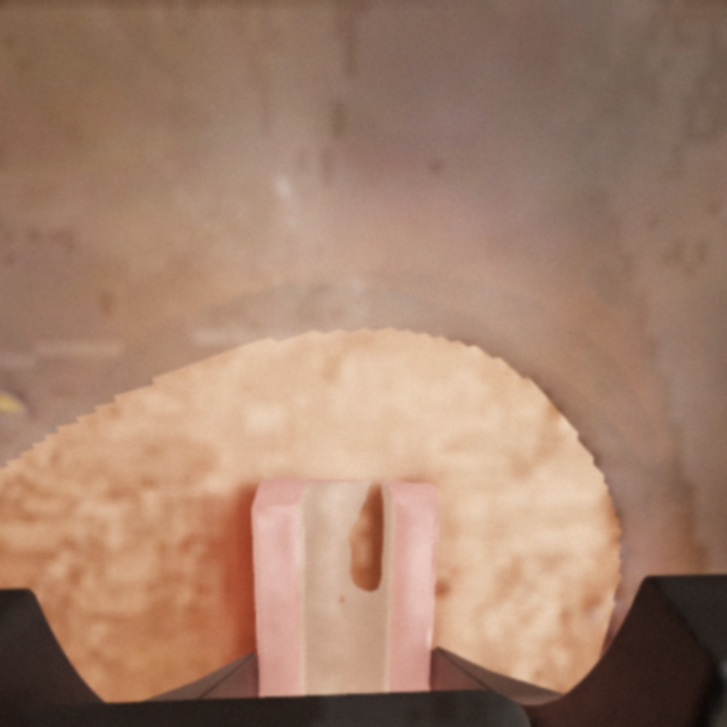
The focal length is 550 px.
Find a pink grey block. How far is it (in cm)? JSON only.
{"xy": [312, 626], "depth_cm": 15.3}
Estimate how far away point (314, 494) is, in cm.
14.3
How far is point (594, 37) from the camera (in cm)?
8.7
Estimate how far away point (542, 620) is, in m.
0.161
